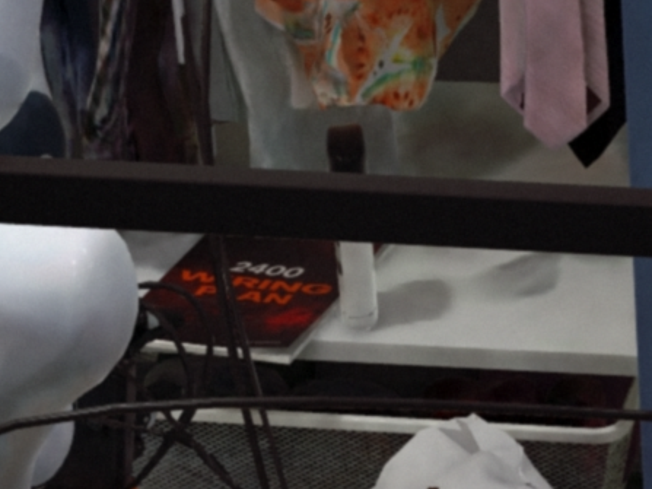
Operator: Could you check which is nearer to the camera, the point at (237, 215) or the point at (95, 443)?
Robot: The point at (237, 215)
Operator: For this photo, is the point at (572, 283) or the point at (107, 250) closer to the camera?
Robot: The point at (107, 250)
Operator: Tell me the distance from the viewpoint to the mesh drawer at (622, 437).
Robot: 267 centimeters
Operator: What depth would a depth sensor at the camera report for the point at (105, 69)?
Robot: 269 centimeters
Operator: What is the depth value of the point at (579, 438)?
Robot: 266 centimeters
